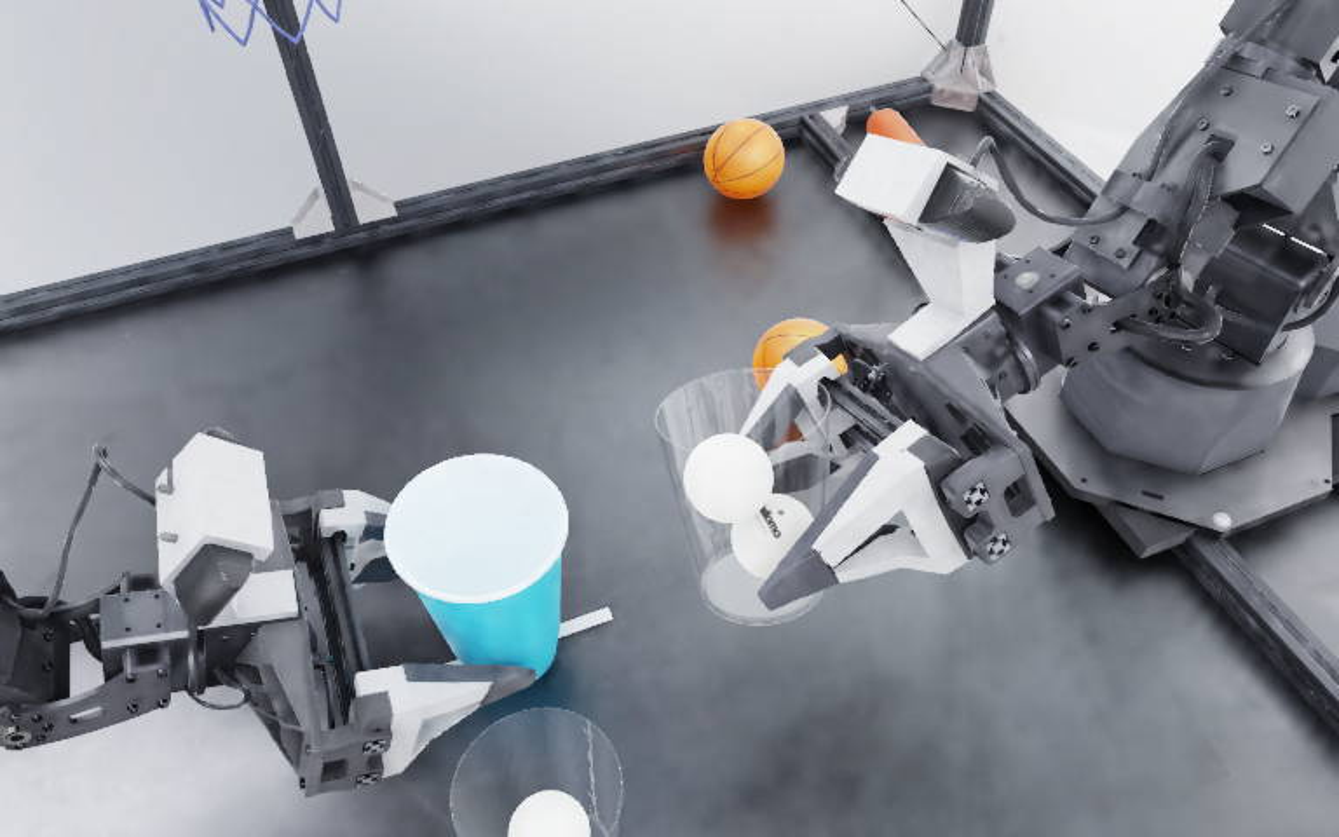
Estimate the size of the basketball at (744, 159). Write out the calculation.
Real span: about 6.5 cm
Endpoints: (744, 118), (744, 198)
Apparent span = 198 - 118 = 80 px
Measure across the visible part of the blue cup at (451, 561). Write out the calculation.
Real span: about 8.5 cm
Endpoints: (387, 556), (561, 571)
Apparent span = sqrt((561 - 387)^2 + (571 - 556)^2) = 175 px
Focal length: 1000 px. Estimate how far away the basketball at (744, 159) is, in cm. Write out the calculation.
Depth = focal length * real span / apparent span = 1000 * 6.5 / 80 = 81.2 cm
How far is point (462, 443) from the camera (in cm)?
68.7
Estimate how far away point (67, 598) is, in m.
0.61
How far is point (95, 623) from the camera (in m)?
0.47
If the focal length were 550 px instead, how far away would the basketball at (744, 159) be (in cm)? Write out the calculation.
Depth = focal length * real span / apparent span = 550 * 6.5 / 80 = 44.7 cm
